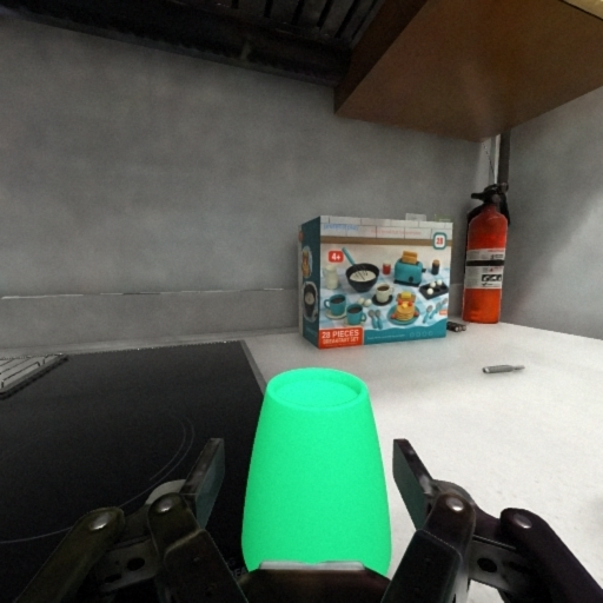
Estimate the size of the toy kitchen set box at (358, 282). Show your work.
Actual size ≈ 30.5 cm
Edge pixels: (299, 282), (448, 282)
Apparent size = 448 − 299 = 149 px
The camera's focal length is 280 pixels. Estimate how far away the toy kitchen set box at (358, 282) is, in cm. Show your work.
Distance from the camera = focal length × actual size ÷ apparent size = 280 × 30.5 ÷ 149 = 57.3 cm
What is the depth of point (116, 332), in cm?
53.1
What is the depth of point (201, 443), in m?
0.222
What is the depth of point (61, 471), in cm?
19.1
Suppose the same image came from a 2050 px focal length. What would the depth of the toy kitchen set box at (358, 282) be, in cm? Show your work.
Distance from the camera = focal length × actual size ÷ apparent size = 2050 × 30.5 ÷ 149 = 419.6 cm
